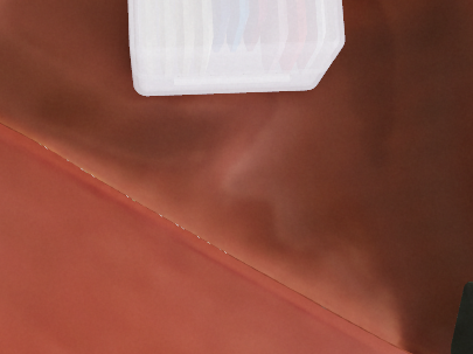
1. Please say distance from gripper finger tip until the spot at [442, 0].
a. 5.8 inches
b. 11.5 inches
a
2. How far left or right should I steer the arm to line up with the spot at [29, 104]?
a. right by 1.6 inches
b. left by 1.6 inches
b
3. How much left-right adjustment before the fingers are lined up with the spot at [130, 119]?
left by 0.5 inches
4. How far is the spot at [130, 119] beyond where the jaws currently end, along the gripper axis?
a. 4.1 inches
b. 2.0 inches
a
